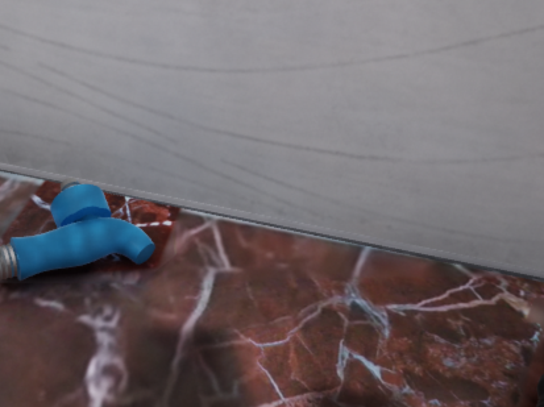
What is the depth value of the surface at column 59, row 34? [cm]
=> In this image, the depth of the surface at column 59, row 34 is roughly 42.0 cm.
Guess how far the surface at column 503, row 70 is from the lens. [cm]
=> Looking through the camera, the surface at column 503, row 70 is about 41.5 cm away.
Where along the depth axis is the surface at column 140, row 395, counting from the camera? [cm]
=> The camera sees the surface at column 140, row 395 at a depth of 28.5 cm.
Who's farther from the camera here, the surface at column 260, row 349 or the surface at column 402, row 165?
=> Looking at the surface at column 260, row 349 and the surface at column 402, row 165, the one further back is the surface at column 402, row 165.
Give the depth of the surface at column 410, row 11 relative to the camera. [cm]
=> The surface at column 410, row 11 appears at a camera distance of 39.6 cm.
Estimate depth: the surface at column 287, row 302. [cm]
=> From where the picture was taken, the surface at column 287, row 302 is about 36.4 cm away.
